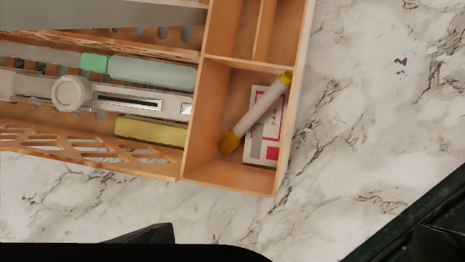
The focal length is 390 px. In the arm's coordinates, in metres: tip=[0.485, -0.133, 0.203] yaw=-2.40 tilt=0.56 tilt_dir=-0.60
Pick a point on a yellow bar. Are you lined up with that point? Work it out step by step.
Yellow bar: at (147, 133)
Spot straight below the gripper: (311, 148)
Error right in the picture ≈ -0.132 m
Error up in the picture ≈ 0.014 m
Picture right, in the arm's axes = (cos(yaw), sin(yaw)) = (cos(-2.40), sin(-2.40)) = (-0.737, -0.675)
Picture up, in the arm's axes = (-sin(yaw), cos(yaw)) = (0.675, -0.737)
Move = error right · picture right + error up · picture up = -0.132 · (-0.737, -0.675) + 0.014 · (0.675, -0.737) = (0.107, 0.079) m
New position = tip + move = (0.485, -0.133) + (0.107, 0.079) = (0.592, -0.054) m
Distance to move = √(0.107² + 0.079²) = 0.133 m
Lined up (within 0.02 m)? 0.133 ≥ 0.02, so no
